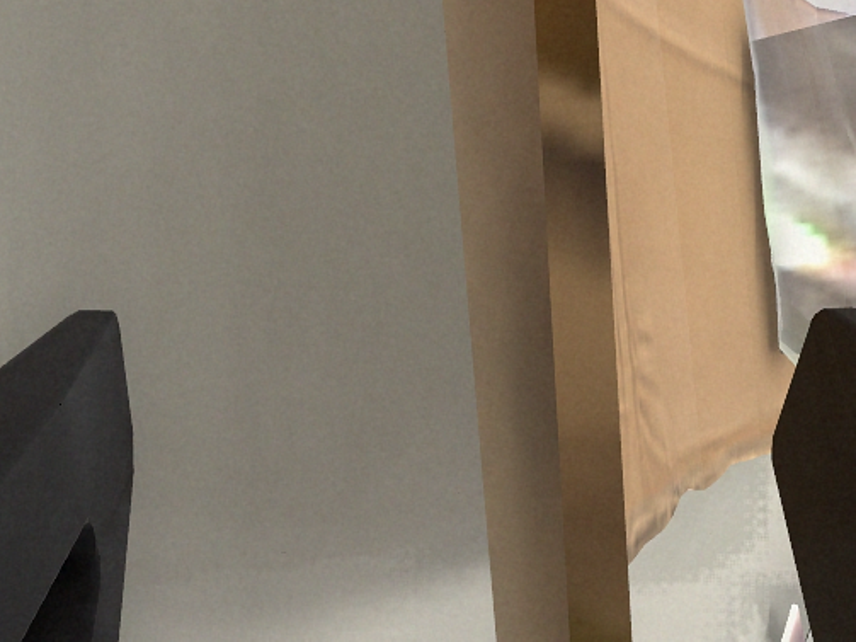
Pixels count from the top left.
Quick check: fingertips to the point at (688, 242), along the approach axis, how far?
Approximately 10.5 centimetres
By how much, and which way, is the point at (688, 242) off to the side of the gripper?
Right: 5.6 centimetres
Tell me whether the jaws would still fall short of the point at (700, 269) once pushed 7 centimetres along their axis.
Yep
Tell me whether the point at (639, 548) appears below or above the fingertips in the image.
Below
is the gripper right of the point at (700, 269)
Nope
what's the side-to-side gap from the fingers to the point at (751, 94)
Right: 8.5 centimetres
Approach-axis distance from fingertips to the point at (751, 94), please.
Approximately 16.3 centimetres
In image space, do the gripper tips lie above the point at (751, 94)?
Nope
